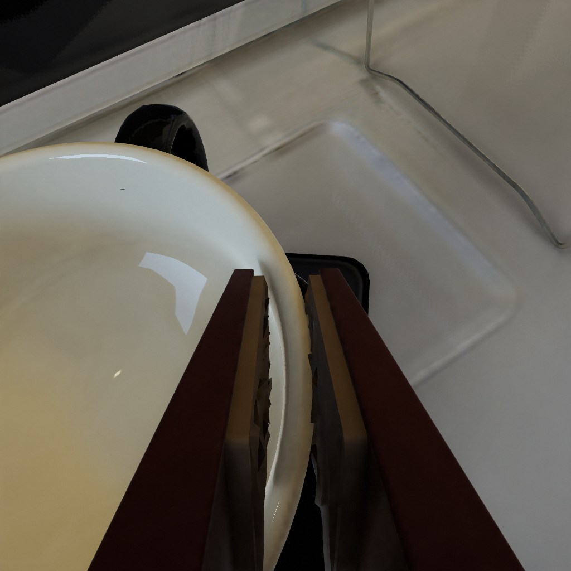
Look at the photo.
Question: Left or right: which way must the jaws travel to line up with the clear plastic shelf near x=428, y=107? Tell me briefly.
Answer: That's right.

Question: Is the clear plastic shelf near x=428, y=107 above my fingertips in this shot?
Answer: Yes.

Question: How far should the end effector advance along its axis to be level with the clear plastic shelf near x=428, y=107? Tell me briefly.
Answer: That'd be 16.5 cm.

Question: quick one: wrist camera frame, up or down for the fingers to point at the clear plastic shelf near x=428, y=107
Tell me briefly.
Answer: Up from the camera's view.

